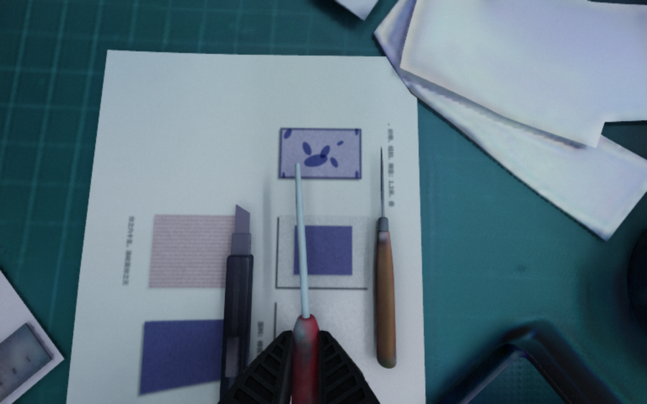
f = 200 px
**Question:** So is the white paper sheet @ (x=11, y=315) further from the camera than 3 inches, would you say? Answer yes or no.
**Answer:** Yes

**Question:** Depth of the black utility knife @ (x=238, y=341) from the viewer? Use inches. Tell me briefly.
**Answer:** I'd estimate 4.5 inches.

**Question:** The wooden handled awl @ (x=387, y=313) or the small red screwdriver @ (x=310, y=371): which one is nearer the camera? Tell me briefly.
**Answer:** I'd say the small red screwdriver.

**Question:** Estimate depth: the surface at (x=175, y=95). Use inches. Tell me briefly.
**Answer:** 5.3 inches.

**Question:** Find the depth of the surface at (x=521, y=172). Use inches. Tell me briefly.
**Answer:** Estimated at 5.2 inches.

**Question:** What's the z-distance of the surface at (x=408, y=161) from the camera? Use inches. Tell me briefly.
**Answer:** Maybe 5.2 inches.

